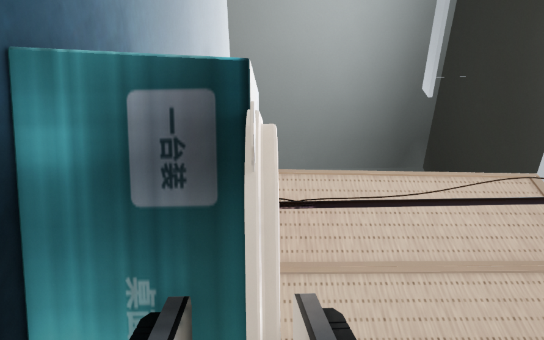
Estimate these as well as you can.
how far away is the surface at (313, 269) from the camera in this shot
approximately 1.4 meters
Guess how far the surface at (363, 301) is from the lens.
approximately 1.3 meters
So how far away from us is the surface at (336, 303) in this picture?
approximately 1.3 meters
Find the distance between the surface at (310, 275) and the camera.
approximately 1.3 meters
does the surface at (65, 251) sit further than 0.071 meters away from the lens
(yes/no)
yes
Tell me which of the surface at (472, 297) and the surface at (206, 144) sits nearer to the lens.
the surface at (206, 144)
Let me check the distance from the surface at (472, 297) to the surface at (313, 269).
approximately 0.4 meters
